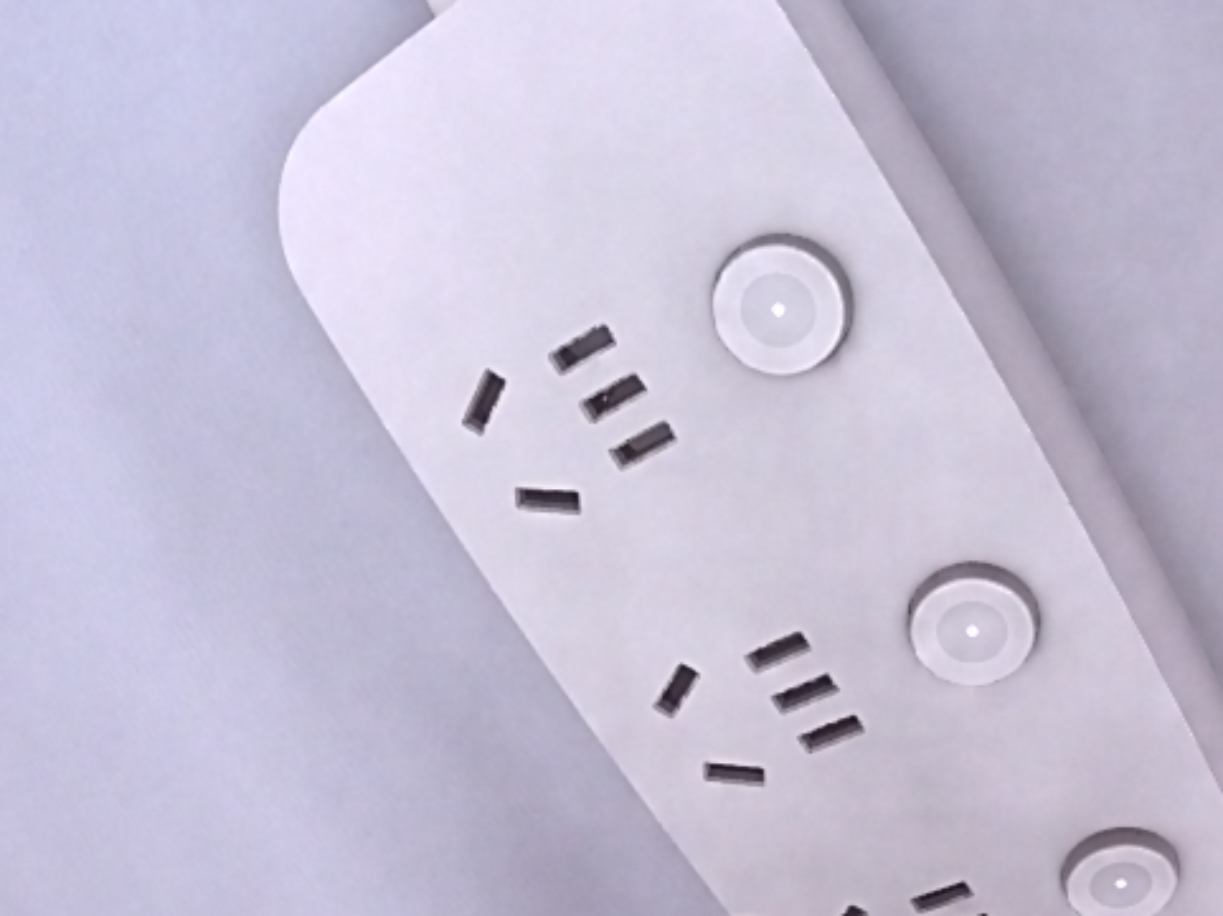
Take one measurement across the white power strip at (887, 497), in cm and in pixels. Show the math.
Real size ≈ 7.1 cm
Edge pixels: (567, 694), (1065, 388)
Size in pixels = sqrt((1065 - 567)^2 + (694 - 388)^2) = 584 px
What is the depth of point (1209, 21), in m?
0.135
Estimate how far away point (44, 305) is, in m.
0.189
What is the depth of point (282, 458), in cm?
18.4
